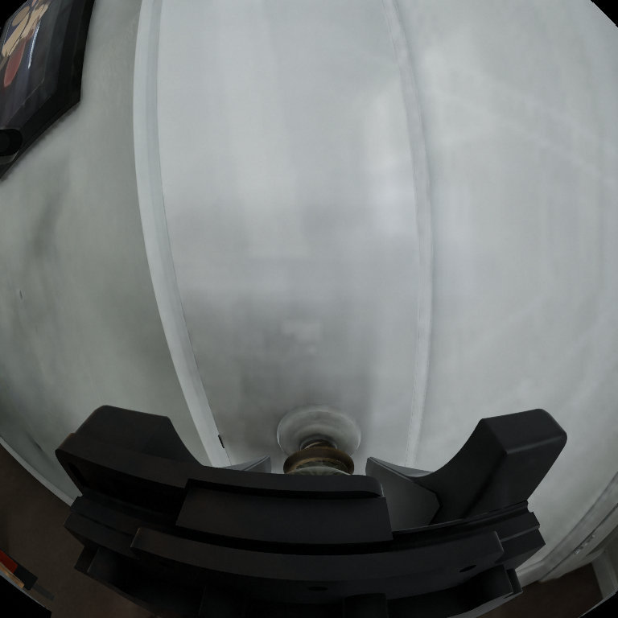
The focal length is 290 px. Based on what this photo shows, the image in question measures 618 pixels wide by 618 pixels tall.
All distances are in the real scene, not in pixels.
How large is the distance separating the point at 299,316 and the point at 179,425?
31.2 centimetres

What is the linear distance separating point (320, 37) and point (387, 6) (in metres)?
0.05

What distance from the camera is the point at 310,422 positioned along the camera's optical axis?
156 mm

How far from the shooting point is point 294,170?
12.0cm

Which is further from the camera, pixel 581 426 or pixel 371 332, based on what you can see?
pixel 581 426

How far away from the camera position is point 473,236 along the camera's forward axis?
5.46 inches

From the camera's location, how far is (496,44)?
0.318ft

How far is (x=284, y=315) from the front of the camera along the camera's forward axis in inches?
5.62

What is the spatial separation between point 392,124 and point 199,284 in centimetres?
12.3

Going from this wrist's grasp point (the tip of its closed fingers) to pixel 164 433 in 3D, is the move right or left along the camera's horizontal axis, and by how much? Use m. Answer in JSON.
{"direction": "left", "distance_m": 0.032}

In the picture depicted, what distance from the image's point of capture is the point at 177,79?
4.09 inches

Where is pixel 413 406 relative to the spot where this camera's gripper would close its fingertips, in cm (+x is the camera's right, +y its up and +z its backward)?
(5.9, 2.7, -1.6)

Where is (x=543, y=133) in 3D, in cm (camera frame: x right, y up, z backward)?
(14.7, 11.0, -11.4)

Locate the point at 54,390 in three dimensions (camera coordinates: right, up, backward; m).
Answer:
(-0.547, -0.176, -0.431)

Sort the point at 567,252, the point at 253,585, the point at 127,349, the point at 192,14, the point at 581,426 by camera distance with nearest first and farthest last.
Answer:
the point at 253,585 < the point at 192,14 < the point at 567,252 < the point at 581,426 < the point at 127,349

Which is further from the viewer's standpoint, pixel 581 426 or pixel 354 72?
pixel 581 426

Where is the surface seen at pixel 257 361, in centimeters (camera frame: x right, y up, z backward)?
(-2.7, -2.8, -15.2)

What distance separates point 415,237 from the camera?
0.13m

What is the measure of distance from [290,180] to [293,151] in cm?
1.4

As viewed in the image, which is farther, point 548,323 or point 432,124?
point 548,323

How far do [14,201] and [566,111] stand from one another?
0.74 meters

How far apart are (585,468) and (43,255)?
848mm

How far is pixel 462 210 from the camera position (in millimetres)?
135

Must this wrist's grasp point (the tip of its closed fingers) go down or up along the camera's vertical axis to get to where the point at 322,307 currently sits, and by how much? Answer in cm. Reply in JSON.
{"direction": "up", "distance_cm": 8.6}

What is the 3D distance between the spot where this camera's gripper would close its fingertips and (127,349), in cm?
30.1

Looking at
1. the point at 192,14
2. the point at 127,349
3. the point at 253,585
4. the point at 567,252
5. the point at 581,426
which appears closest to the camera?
the point at 253,585

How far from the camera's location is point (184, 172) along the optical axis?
121mm
